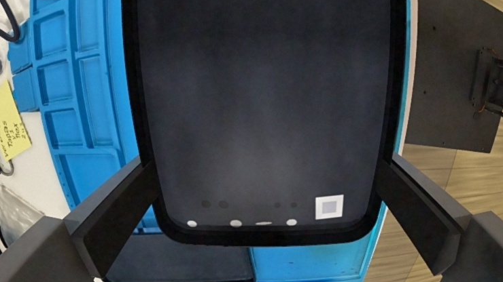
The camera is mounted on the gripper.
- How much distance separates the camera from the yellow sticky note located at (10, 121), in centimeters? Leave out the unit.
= 17.6
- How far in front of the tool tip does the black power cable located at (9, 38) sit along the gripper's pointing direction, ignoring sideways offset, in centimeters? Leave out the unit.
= 8.5
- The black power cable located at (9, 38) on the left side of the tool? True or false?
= True.
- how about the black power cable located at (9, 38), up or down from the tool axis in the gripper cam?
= up
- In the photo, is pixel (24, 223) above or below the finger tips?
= Below.
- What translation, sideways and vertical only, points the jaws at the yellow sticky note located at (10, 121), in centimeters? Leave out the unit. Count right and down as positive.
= [-26.8, -0.1]
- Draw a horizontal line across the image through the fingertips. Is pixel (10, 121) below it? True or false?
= False.
